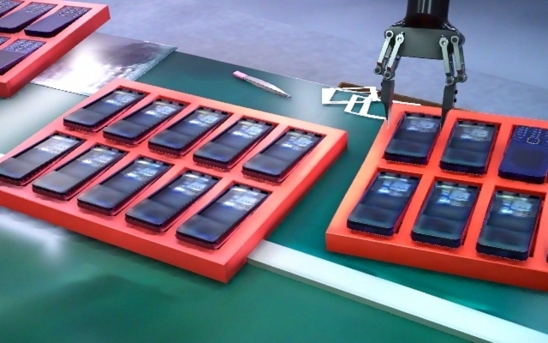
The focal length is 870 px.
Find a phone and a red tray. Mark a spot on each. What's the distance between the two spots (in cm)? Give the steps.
Phone: at (402, 145), depth ≈ 106.2 cm
Red tray: at (83, 27), depth ≈ 146.1 cm
Gap in the image plane ≈ 52.2 cm
Depth gap = 146.1 - 106.2 = 39.9 cm
Total distance = √(gap in the image plane² + depth gap²) = √(52.2² + 39.9²) = 65.7 cm
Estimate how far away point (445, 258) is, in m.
0.91
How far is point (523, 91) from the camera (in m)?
2.64
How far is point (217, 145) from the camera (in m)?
1.09
